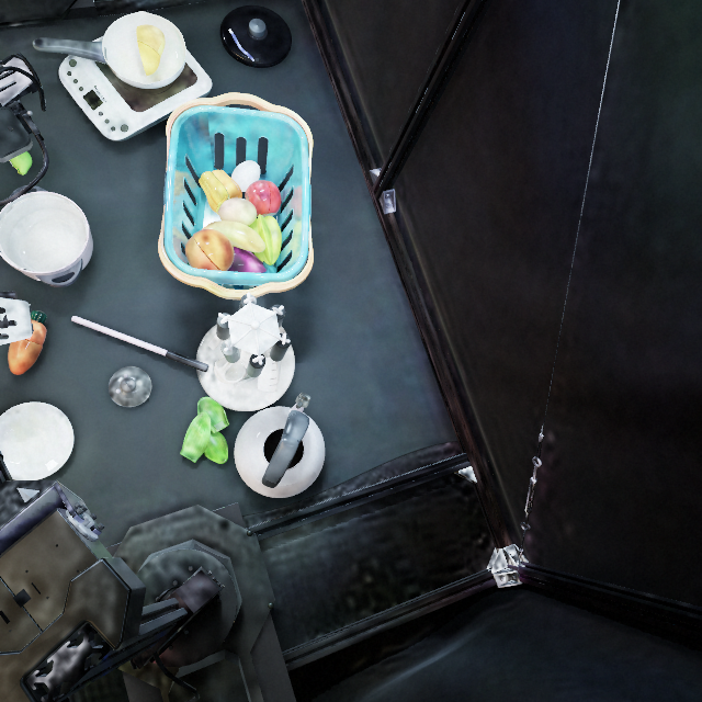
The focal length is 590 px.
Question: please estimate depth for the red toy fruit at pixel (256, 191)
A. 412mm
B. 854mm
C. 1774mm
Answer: B

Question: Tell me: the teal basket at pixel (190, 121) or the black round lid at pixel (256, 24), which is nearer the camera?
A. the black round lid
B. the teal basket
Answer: B

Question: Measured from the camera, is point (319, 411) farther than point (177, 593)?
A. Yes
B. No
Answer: A

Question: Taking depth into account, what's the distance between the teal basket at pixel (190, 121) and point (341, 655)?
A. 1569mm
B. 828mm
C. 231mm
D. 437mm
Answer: B

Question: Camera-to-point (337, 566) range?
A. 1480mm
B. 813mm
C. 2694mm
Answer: B

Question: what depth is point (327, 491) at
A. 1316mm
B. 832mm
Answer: B

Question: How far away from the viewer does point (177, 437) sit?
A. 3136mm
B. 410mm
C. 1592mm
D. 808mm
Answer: D

